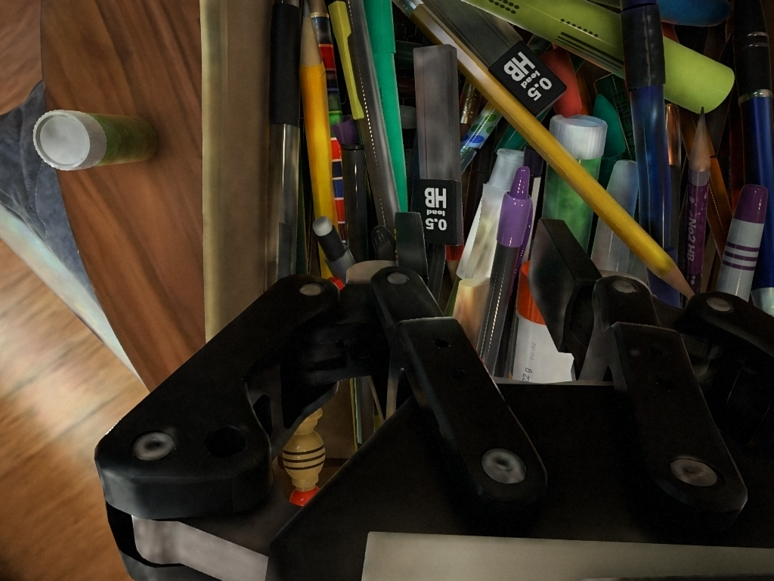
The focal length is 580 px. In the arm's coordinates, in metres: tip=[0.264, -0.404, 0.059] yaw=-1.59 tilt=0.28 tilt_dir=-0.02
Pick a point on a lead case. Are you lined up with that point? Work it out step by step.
Lead case: pixel (438, 90)
Spot straight below the gripper: (451, 220)
Error right in the picture: about -0.009 m
Error up in the picture: about 0.045 m
Picture right, in the arm's axes = (cos(yaw), sin(yaw)) = (cos(-1.59), sin(-1.59)) = (-0.019, -1.000)
Picture up, in the arm's axes = (-sin(yaw), cos(yaw)) = (1.000, -0.019)
Move = error right * picture right + error up * picture up = -0.009 * (-0.019, -1.000) + 0.045 * (1.000, -0.019) = (0.045, 0.008) m
New position = tip + move = (0.264, -0.404) + (0.045, 0.008) = (0.309, -0.396) m
Length of the move = sqrt(0.045^2 + 0.008^2) = 0.046 m
Lined up (within 0.02 m)? 0.046 >= 0.02, so no
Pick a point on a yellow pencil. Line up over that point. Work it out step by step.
Yellow pencil: pixel (474, 75)
Spot straight below the gripper: (451, 220)
Error right in the picture: about 0.004 m
Error up in the picture: about 0.051 m
Picture right, in the arm's axes = (cos(yaw), sin(yaw)) = (cos(-1.59), sin(-1.59)) = (-0.019, -1.000)
Picture up, in the arm's axes = (-sin(yaw), cos(yaw)) = (1.000, -0.019)
Move = error right * picture right + error up * picture up = 0.004 * (-0.019, -1.000) + 0.051 * (1.000, -0.019) = (0.051, -0.005) m
New position = tip + move = (0.264, -0.404) + (0.051, -0.005) = (0.315, -0.409) m
Length of the move = sqrt(0.051^2 + (-0.005)^2) = 0.051 m
Lined up already (within 0.02 m)? 0.051 >= 0.02, so no
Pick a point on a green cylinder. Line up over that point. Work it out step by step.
Green cylinder: pixel (87, 133)
Spot straight below the gripper: (451, 220)
Error right in the picture: about -0.121 m
Error up in the picture: about 0.024 m
Picture right, in the arm's axes = (cos(yaw), sin(yaw)) = (cos(-1.59), sin(-1.59)) = (-0.019, -1.000)
Picture up, in the arm's axes = (-sin(yaw), cos(yaw)) = (1.000, -0.019)
Move = error right * picture right + error up * picture up = -0.121 * (-0.019, -1.000) + 0.024 * (1.000, -0.019) = (0.026, 0.121) m
New position = tip + move = (0.264, -0.404) + (0.026, 0.121) = (0.290, -0.283) m
Length of the move = sqrt(0.026^2 + 0.121^2) = 0.124 m
Lined up already (within 0.02 m)? 0.124 >= 0.02, so no
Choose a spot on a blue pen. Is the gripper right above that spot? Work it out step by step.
Blue pen: pixel (639, 38)
Spot straight below the gripper: (451, 220)
Error right in the picture: about 0.051 m
Error up in the picture: about 0.063 m
Picture right, in the arm's axes = (cos(yaw), sin(yaw)) = (cos(-1.59), sin(-1.59)) = (-0.019, -1.000)
Picture up, in the arm's axes = (-sin(yaw), cos(yaw)) = (1.000, -0.019)
Move = error right * picture right + error up * picture up = 0.051 * (-0.019, -1.000) + 0.063 * (1.000, -0.019) = (0.062, -0.052) m
New position = tip + move = (0.264, -0.404) + (0.062, -0.052) = (0.326, -0.456) m
Length of the move = sqrt(0.062^2 + (-0.052)^2) = 0.081 m
Lined up (within 0.02 m)? 0.081 >= 0.02, so no
